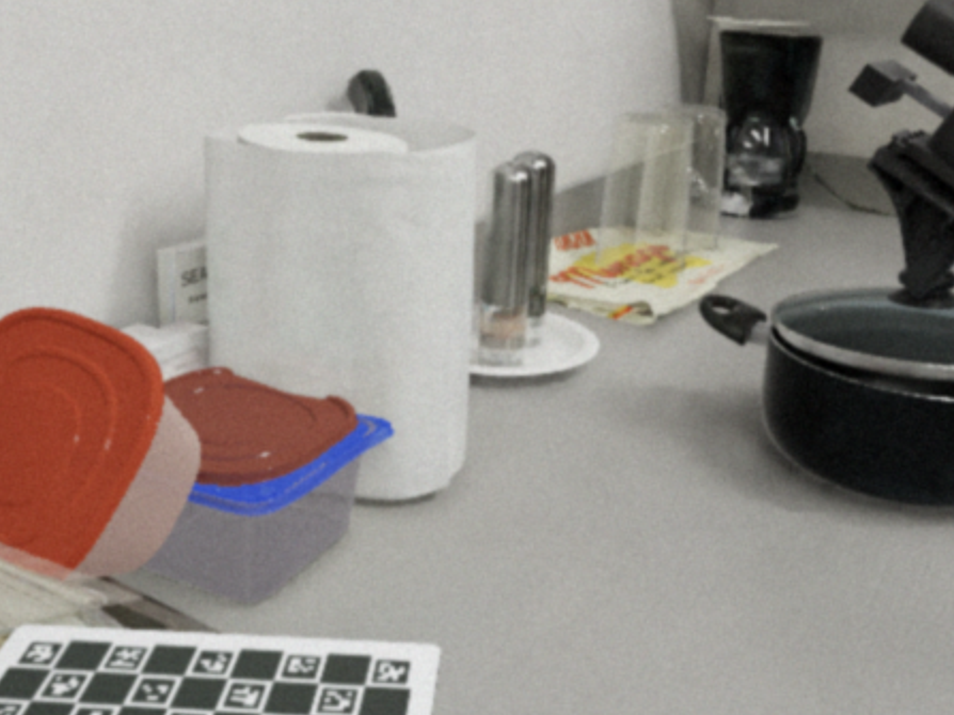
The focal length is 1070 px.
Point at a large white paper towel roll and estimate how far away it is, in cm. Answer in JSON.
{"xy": [389, 237], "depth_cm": 77.4}
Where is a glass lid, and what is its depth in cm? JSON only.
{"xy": [944, 323], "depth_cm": 84.7}
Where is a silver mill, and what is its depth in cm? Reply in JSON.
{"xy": [500, 336], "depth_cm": 111.8}
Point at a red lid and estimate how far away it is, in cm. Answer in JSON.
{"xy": [261, 438], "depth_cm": 74.5}
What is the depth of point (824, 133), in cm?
201.8
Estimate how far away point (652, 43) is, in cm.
181.7
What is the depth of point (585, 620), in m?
0.709
